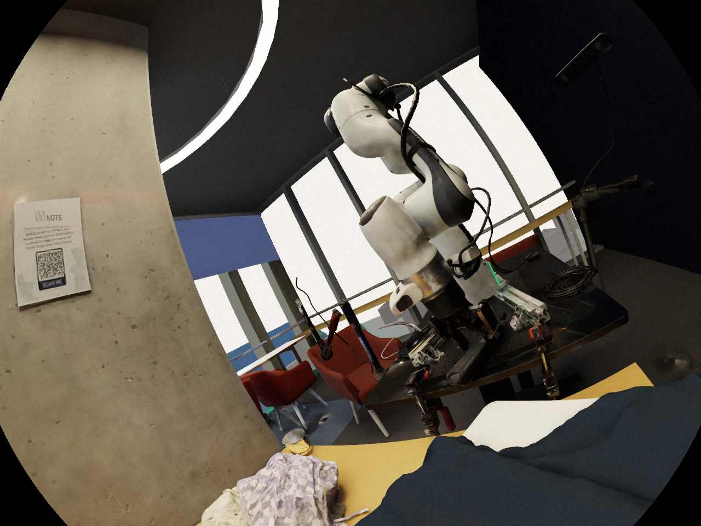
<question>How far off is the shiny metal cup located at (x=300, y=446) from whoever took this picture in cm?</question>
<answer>57.0 cm</answer>
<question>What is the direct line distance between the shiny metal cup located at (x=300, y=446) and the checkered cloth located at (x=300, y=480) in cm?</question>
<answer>25.5 cm</answer>
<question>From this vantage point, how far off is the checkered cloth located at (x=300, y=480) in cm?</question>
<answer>34.2 cm</answer>
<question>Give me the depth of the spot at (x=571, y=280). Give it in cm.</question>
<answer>53.7 cm</answer>
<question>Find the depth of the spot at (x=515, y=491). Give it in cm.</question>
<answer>11.5 cm</answer>
